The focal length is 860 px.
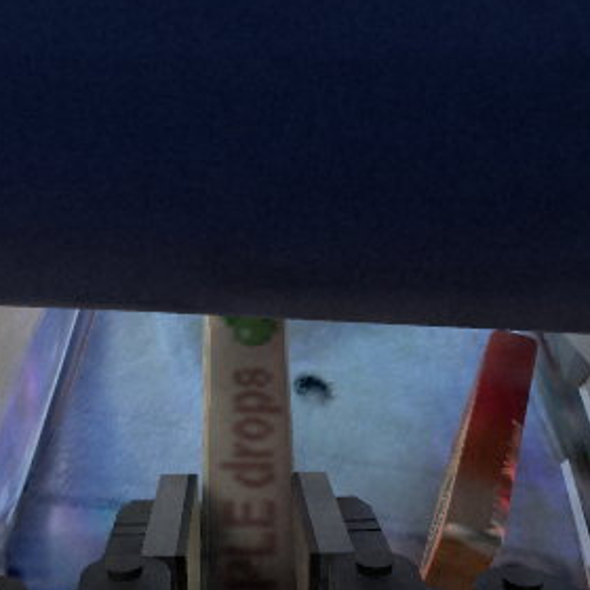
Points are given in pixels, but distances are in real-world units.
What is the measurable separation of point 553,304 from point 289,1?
0.03 metres

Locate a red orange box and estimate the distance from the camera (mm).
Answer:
[506, 397], 185 mm

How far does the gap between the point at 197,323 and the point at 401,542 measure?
0.10 m

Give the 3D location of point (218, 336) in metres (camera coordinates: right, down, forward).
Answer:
(-0.015, 0.008, 0.168)

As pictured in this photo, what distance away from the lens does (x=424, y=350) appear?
0.25 metres

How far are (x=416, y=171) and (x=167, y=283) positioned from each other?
19 mm

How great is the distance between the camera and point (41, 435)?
0.711 ft

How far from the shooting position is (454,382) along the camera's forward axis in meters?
0.24

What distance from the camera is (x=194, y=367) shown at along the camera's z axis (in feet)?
0.81

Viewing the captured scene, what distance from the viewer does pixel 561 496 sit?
0.21 meters

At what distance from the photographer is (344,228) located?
4.3 centimetres

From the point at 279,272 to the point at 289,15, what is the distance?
0.02m

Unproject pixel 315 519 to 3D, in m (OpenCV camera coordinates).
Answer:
(0.003, 0.035, 0.131)

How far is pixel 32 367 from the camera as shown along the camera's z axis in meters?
0.21

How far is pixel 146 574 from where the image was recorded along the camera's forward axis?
0.358 ft
